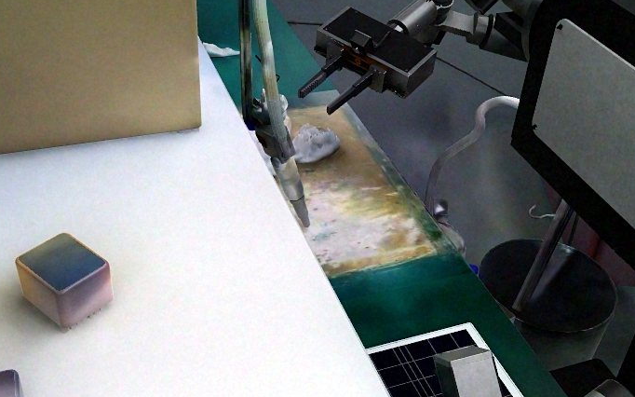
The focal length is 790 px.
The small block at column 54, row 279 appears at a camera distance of 17.6 inches.
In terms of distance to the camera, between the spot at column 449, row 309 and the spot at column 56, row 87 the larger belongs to the spot at column 449, row 309.
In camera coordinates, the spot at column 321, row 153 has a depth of 53.5 inches.
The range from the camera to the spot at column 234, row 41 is 67.9 inches.
